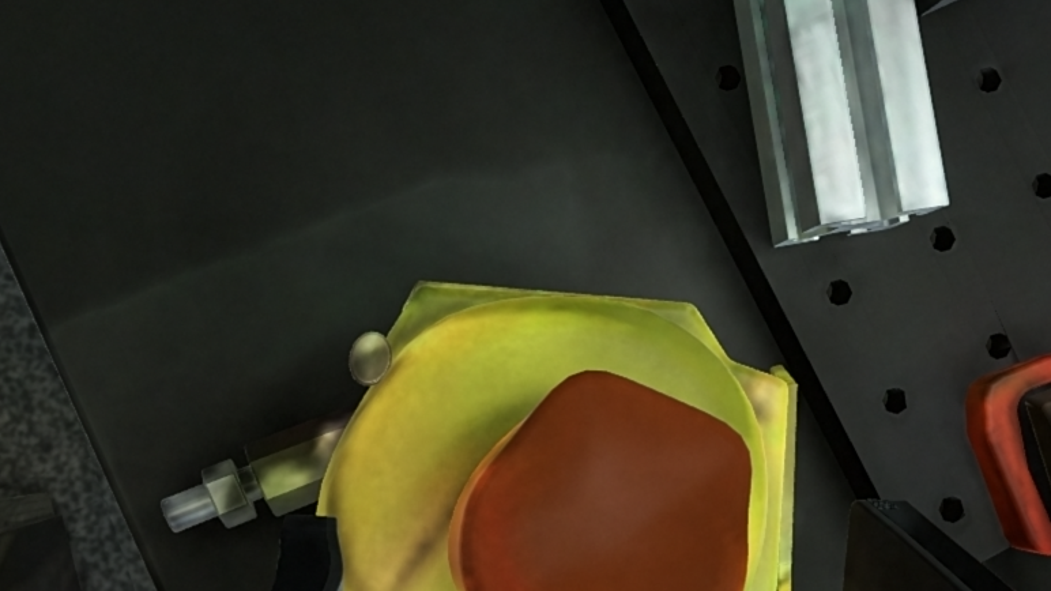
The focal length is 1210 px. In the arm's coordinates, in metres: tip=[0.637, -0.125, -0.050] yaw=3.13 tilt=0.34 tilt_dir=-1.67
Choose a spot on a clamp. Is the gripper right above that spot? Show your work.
Clamp: at (1021, 509)
Going straight down, the gripper lands at: (562, 544)
Offset right in the picture ~ 0.105 m
Offset up in the picture ~ 0.000 m
Picture right, in the arm's axes = (cos(yaw), sin(yaw)) = (cos(3.13), sin(3.13)) = (-1.000, 0.012)
Picture up, in the arm's axes = (-sin(yaw), cos(yaw)) = (-0.012, -1.000)
Move = offset right * picture right + offset up * picture up = 0.105 * (-1.000, 0.012) + 0.000 * (-0.012, -1.000) = (-0.105, 0.001) m
New position = tip + move = (0.637, -0.125) + (-0.105, 0.001) = (0.532, -0.124) m
Length of the move = sqrt((-0.105)**2 + 0.001**2) = 0.105 m
Lined up (within 0.02 m)? 0.105 >= 0.02, so no
